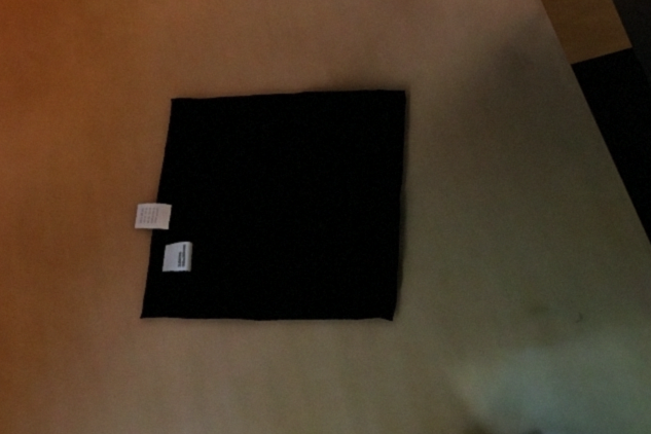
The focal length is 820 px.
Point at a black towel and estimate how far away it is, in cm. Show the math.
Location: (231, 192)
Edges: (138, 205), (399, 205)
Size in pixels = 399 - 138 = 261 px
Physical size ≈ 33.8 cm
Distance = focal length · physical size / size in pixels = 820 · 33.8 / 261 = 106.2 cm
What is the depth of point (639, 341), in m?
0.892
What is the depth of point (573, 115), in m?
1.011
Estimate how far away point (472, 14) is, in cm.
109.6
